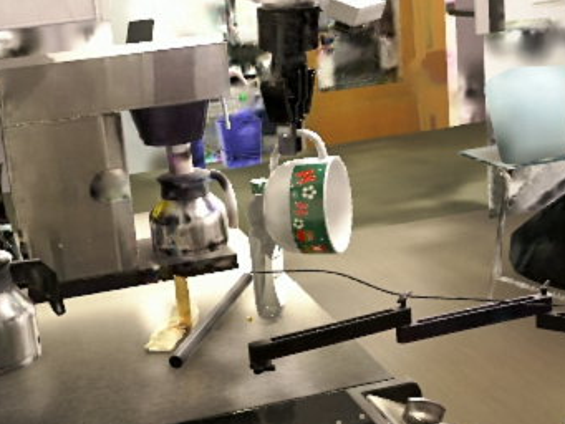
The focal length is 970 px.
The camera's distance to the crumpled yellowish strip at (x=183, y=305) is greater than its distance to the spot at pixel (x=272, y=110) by 1.5 feet.
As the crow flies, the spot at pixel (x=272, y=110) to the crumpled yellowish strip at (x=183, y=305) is 1.8 feet.
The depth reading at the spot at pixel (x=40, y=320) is 5.7 feet.
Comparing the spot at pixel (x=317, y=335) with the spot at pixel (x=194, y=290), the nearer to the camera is the spot at pixel (x=317, y=335).
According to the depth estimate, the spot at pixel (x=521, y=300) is 4.8 feet from the camera.
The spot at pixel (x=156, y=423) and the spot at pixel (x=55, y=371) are 0.9 feet apart.
